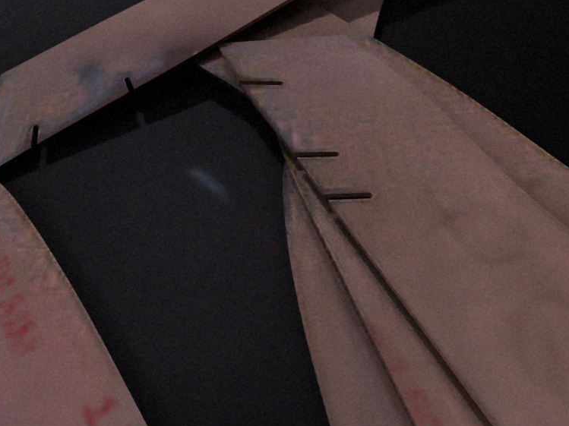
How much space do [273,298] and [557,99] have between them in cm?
10.7

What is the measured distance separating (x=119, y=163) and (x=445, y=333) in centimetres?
10.1

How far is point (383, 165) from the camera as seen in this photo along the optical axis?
0.131 meters

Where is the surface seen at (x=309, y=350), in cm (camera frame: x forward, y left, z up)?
(10.8, -0.5, -2.8)

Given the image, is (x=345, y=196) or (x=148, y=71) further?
(x=148, y=71)

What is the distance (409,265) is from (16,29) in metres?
0.187

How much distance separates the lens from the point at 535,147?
136mm

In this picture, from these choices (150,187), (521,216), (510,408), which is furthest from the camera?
(150,187)

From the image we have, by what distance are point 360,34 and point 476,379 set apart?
0.119 m

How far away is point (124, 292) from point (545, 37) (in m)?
0.160

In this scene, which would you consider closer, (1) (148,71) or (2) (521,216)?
(2) (521,216)

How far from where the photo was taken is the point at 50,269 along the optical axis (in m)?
0.120

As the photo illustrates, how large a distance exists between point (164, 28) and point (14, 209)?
83 mm

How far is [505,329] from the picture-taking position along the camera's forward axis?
0.332 feet

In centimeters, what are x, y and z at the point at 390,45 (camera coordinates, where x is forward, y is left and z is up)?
(18.5, -3.7, 5.8)

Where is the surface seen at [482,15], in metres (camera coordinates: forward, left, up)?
(0.194, -0.071, 0.071)

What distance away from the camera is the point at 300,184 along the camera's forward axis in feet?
0.441

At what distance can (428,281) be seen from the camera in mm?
109

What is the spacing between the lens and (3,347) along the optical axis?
0.106m

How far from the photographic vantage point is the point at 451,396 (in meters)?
0.098

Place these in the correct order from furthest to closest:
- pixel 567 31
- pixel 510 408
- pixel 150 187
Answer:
1. pixel 567 31
2. pixel 150 187
3. pixel 510 408

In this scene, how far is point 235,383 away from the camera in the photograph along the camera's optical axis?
107 mm

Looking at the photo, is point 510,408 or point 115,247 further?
point 115,247
